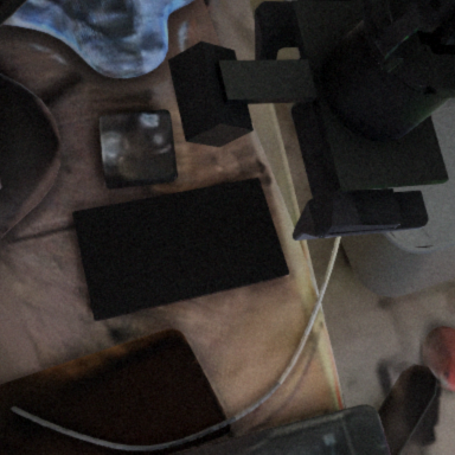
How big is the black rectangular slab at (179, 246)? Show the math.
Physical size ~ 12.3 cm
Endpoints: (82, 266), (274, 227)
Apparent size = sqrt((274 - 82)**2 + (266 - 227)**2) = 196 px
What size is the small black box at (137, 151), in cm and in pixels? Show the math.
Physical size ~ 4.9 cm
Endpoints: (133, 112), (141, 185)
Apparent size = sqrt((141 - 133)**2 + (185 - 112)**2) = 73 px
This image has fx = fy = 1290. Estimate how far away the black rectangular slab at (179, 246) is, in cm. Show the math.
Depth = focal length * physical size / apparent size = 1290 * 12.3 / 196 = 81.0 cm
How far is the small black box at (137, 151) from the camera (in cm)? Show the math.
Depth = focal length * physical size / apparent size = 1290 * 4.9 / 73 = 86.6 cm
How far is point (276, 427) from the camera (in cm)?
77.7
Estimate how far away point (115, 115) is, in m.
0.835
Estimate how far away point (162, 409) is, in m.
0.784
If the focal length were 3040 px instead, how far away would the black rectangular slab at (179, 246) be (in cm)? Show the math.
Depth = focal length * physical size / apparent size = 3040 * 12.3 / 196 = 190.8 cm
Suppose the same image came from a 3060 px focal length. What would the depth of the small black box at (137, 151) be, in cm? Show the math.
Depth = focal length * physical size / apparent size = 3060 * 4.9 / 73 = 205.4 cm
